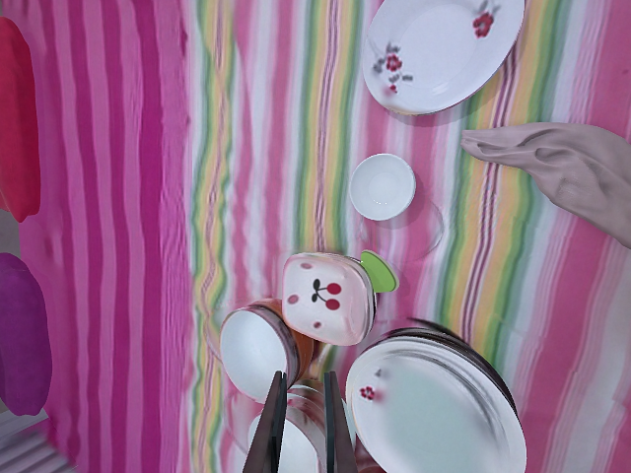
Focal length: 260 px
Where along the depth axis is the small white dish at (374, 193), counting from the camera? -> 33.4 cm
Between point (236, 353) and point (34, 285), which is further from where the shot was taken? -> Point (34, 285)
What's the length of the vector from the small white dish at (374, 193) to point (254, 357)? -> 31.2 cm
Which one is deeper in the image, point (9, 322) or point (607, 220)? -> Point (9, 322)
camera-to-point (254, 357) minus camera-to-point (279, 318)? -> 6.1 cm
